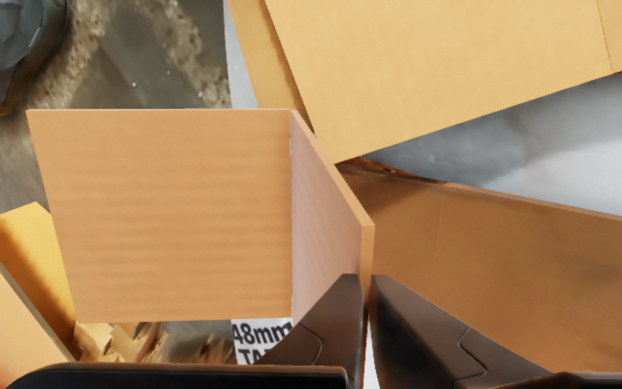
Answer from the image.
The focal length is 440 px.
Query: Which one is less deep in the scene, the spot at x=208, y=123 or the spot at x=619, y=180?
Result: The spot at x=208, y=123
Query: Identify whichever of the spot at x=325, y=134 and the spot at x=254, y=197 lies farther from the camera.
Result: The spot at x=325, y=134
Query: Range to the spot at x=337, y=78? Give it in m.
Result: 0.254 m
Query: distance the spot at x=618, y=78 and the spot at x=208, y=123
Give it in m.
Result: 0.224 m
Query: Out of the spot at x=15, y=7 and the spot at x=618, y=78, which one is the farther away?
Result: The spot at x=15, y=7
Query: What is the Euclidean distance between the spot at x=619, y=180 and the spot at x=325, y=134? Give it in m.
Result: 0.177 m
